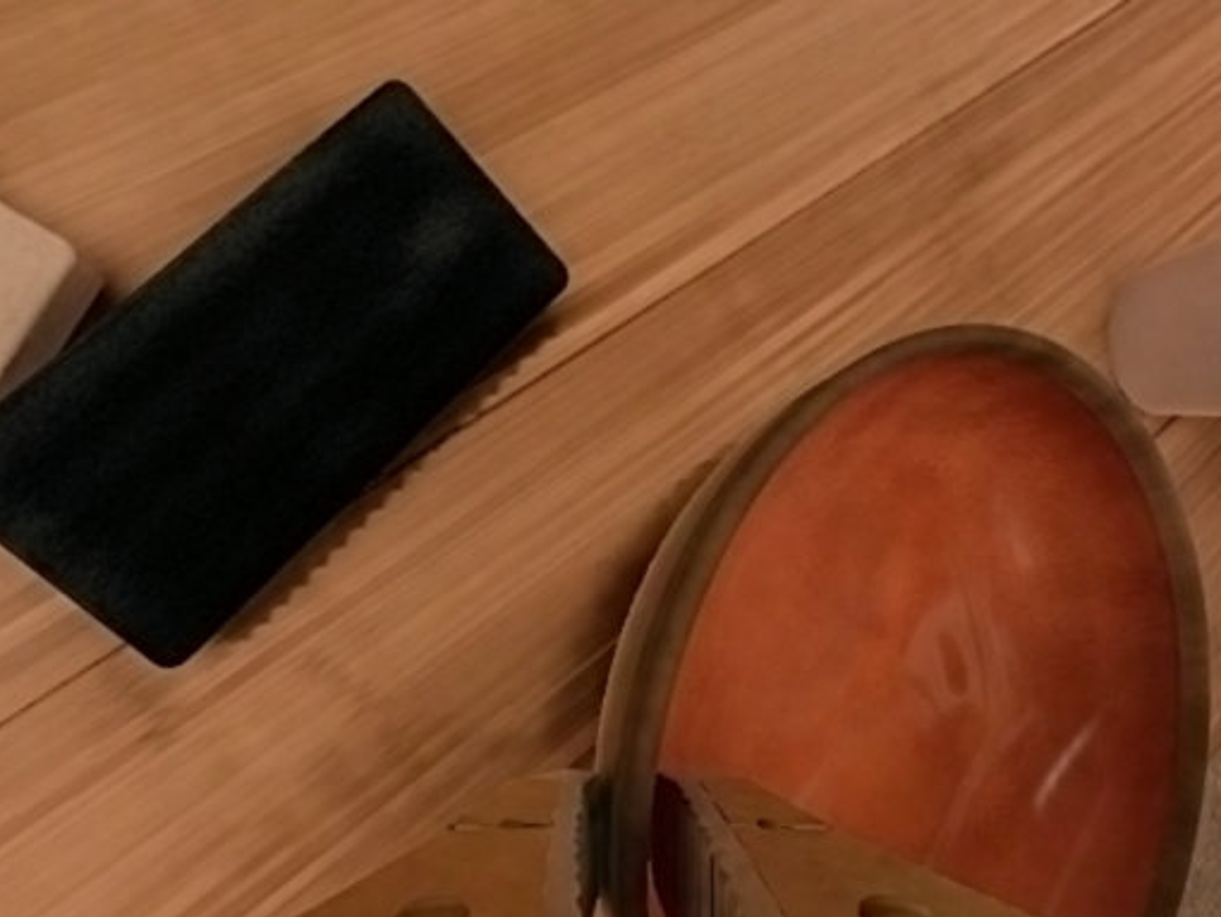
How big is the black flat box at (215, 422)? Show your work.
True span ~ 12.8 cm
Edges: (40, 574), (492, 183)
Span in the image = sqrt((492 - 40)**2 + (574 - 183)**2) = 598 px
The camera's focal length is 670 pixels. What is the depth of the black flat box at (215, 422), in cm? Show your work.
Distance from the camera = focal length * true span / span in the image = 670 * 12.8 / 598 = 14.3 cm
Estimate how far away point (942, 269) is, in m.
0.242
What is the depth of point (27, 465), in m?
0.131
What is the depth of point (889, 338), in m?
0.234
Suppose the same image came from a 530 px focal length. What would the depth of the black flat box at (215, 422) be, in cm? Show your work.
Distance from the camera = focal length * true span / span in the image = 530 * 12.8 / 598 = 11.3 cm
